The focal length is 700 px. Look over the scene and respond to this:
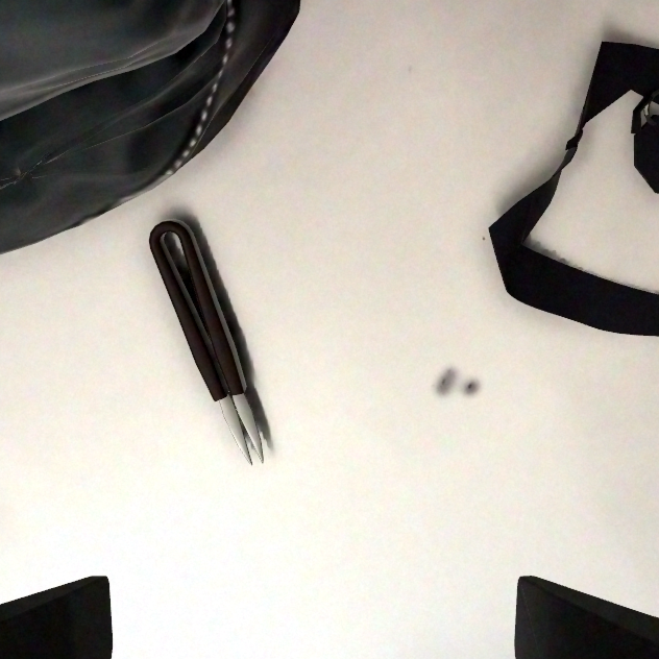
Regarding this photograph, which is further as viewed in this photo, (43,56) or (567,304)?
(567,304)

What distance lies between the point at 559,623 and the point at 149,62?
143mm

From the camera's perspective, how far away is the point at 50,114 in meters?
0.184

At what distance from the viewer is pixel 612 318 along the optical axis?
27.6 cm

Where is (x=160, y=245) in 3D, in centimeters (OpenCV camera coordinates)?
(-6.4, -3.2, 26.6)

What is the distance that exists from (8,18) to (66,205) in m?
0.136

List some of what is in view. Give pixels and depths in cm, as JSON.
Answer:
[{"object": "black strap", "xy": [528, 278], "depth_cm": 26.5}, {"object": "dark brown thread snips", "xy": [219, 384], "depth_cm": 27.9}]

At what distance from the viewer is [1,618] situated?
0.081 meters

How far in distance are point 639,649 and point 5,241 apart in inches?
8.83

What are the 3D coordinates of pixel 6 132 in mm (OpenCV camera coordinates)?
(-86, -52, 187)

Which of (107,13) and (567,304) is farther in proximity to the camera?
(567,304)

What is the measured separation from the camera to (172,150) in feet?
0.742

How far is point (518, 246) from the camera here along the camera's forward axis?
0.262m

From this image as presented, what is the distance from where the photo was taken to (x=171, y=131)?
0.220 m

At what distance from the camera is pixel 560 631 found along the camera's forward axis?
9.4 cm

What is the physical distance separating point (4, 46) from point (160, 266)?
15.6 cm

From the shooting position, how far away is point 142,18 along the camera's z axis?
11.7 cm

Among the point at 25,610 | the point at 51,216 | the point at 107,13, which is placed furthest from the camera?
the point at 51,216
